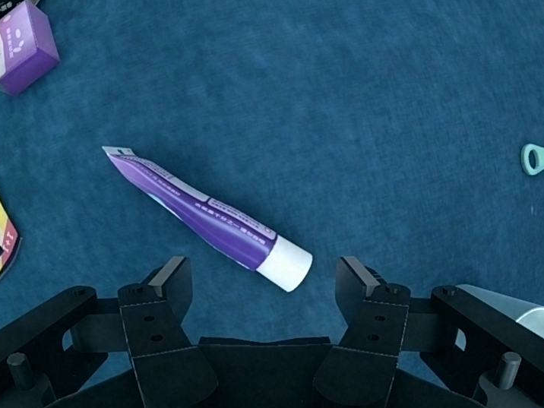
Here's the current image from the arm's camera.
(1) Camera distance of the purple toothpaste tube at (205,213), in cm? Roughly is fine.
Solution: 22
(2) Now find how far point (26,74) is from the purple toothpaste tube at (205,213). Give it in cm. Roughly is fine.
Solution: 22
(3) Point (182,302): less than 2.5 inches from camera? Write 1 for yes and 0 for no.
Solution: 0
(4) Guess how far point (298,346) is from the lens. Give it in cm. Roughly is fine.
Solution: 7
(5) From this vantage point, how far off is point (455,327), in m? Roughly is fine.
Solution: 0.09
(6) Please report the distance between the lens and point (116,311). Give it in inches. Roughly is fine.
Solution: 3
